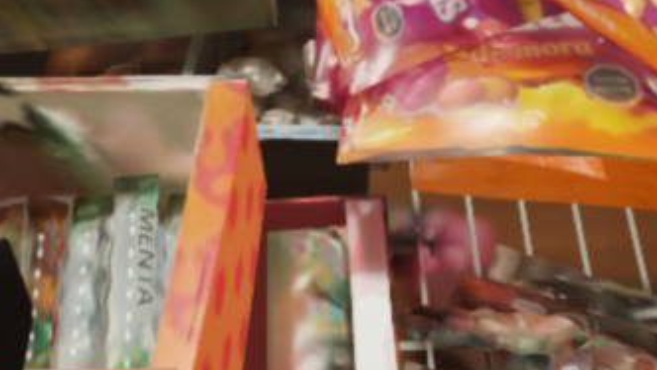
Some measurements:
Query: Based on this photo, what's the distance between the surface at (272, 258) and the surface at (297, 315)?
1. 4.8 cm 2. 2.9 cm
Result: 2
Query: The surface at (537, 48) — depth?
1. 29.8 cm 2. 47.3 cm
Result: 1
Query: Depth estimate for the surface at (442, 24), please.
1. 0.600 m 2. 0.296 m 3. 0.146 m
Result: 2
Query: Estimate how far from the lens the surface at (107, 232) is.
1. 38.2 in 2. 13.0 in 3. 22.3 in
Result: 2
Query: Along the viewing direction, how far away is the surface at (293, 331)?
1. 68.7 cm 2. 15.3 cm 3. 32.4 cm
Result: 3
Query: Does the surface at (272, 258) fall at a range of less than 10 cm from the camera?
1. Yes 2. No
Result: 2
